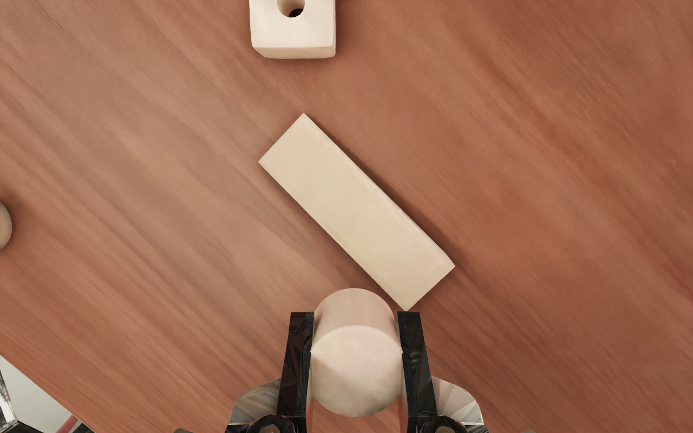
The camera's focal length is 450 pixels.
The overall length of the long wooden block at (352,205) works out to 9.1 cm.
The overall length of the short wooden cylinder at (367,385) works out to 3.9 cm.
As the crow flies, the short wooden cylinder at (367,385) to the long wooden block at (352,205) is 8.2 cm.
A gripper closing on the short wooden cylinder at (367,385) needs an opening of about 2.6 cm.
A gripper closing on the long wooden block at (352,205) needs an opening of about 2.9 cm.
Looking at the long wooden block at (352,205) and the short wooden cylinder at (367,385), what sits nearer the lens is the short wooden cylinder.
